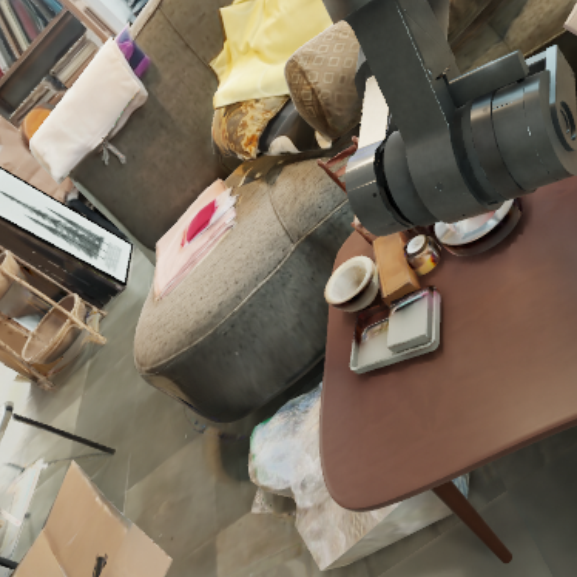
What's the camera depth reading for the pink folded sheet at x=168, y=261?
The depth is 6.0 ft.

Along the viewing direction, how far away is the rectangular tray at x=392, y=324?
Maybe 3.4 ft.

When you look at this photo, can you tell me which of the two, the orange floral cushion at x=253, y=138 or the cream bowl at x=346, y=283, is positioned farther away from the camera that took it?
The orange floral cushion is further away.

